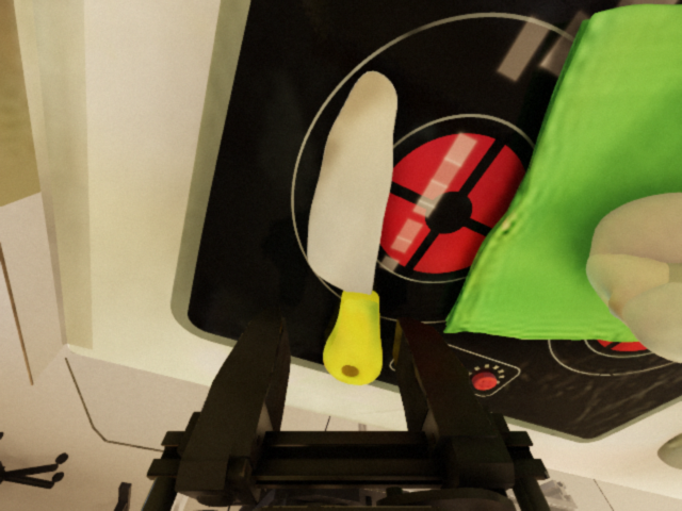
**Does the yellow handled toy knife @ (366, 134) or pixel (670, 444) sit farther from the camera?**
Pixel (670, 444).

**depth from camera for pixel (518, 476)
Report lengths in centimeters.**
6.8 centimeters.

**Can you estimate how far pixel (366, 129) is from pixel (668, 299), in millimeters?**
83 millimeters.

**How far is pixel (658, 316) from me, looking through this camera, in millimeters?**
62 millimeters.

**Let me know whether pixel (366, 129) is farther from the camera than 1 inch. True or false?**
True.

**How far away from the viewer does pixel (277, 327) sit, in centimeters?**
9.4 centimeters.

